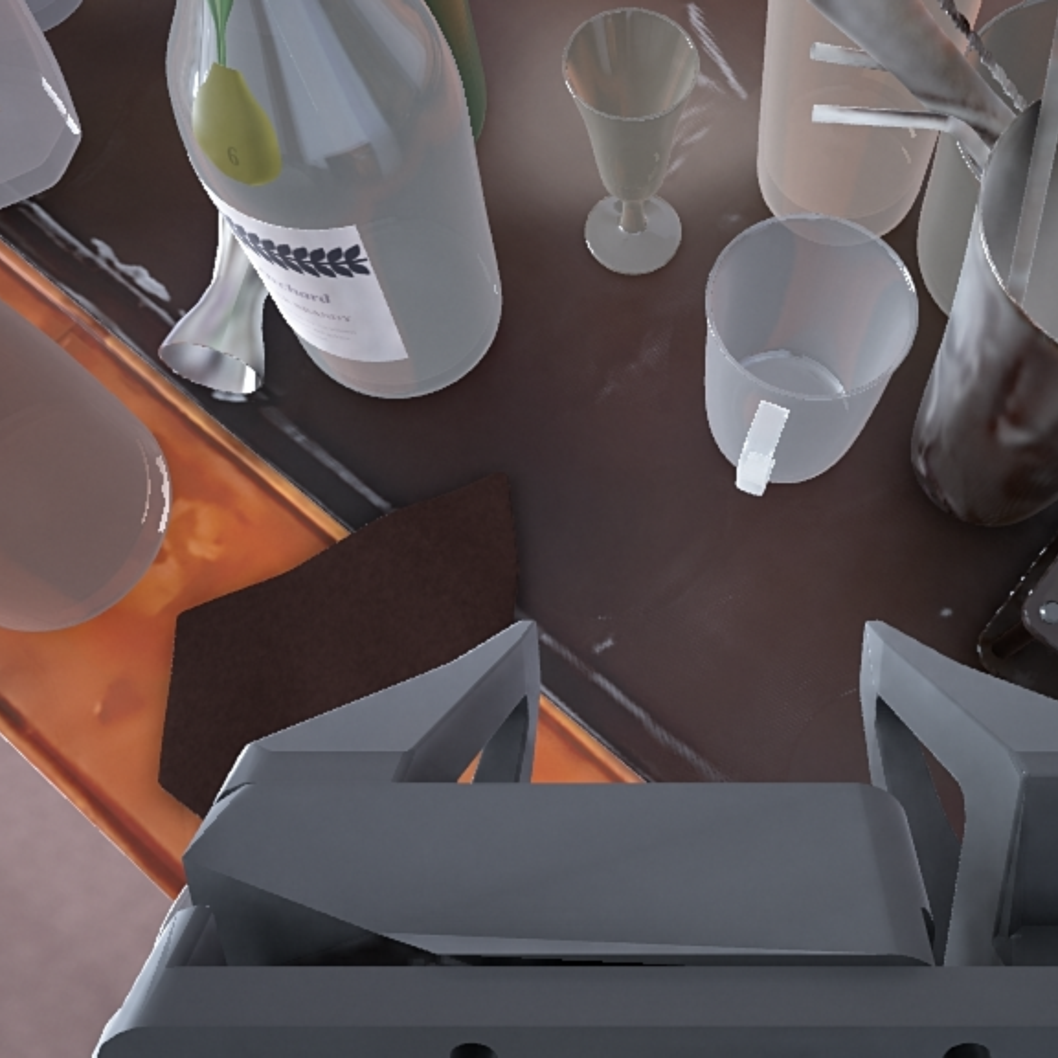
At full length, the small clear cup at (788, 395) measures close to ten centimetres.
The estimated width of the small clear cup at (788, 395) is seven centimetres.
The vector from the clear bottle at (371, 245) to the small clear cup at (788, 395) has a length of fourteen centimetres.
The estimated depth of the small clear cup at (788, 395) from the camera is thirty-five centimetres.
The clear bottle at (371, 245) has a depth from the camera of thirty-five centimetres.
